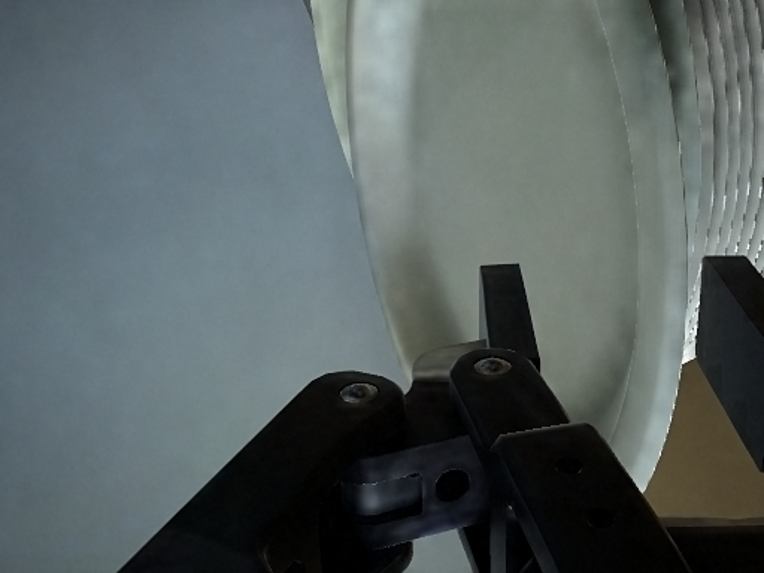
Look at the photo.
How far are you from the surface at (269, 393)? Measure from the fingertips.
0.353 meters

you need to point at the surface at (72, 524) - up or down in your camera picture?
down

Robot, is the surface at (236, 405) under 0.2 meters from your finger tips? True or false?
false

